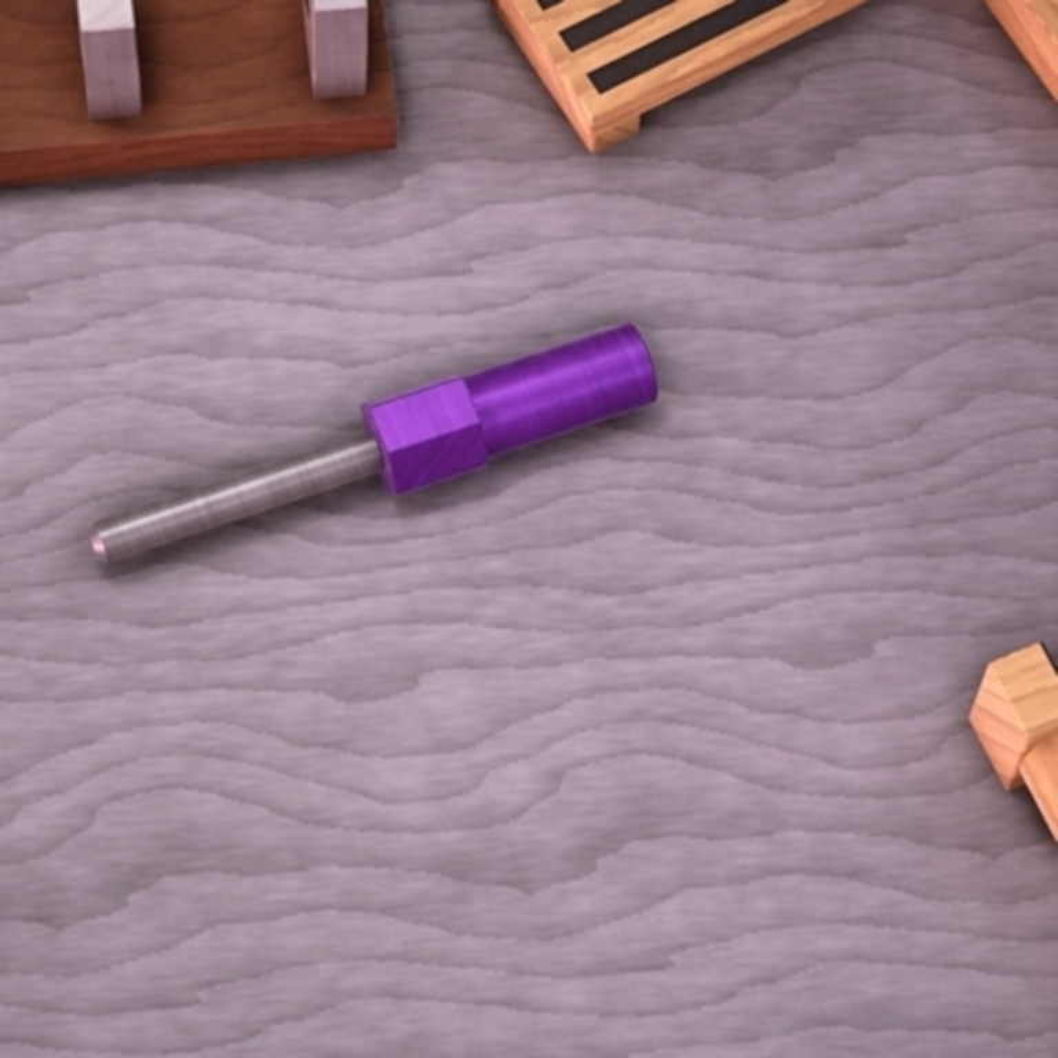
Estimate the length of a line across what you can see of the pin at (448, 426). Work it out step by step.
True span ≈ 8.2 cm
Edge pixels: (91, 545), (651, 359)
Apparent span = √((651 - 91)² + (545 - 359)²) = 590 px
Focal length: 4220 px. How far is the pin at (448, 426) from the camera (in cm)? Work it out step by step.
Distance = focal length · true span / apparent span = 4220 · 8.2 / 590 = 58.7 cm
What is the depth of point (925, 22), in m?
0.63
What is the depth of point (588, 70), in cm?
60.6
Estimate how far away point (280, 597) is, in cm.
58.7
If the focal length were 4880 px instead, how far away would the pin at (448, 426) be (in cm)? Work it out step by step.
Distance = focal length · true span / apparent span = 4880 · 8.2 / 590 = 67.8 cm
